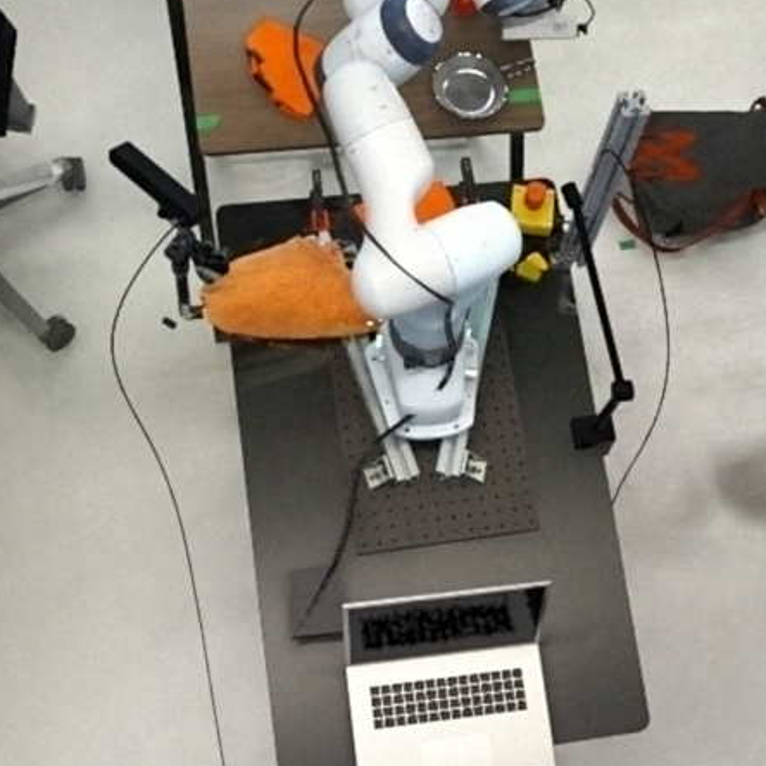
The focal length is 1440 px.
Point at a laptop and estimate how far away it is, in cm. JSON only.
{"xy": [456, 656], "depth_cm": 229.2}
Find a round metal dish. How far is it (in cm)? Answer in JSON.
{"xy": [482, 90], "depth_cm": 266.1}
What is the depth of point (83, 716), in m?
2.925
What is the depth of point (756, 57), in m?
3.608
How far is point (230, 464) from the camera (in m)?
3.120
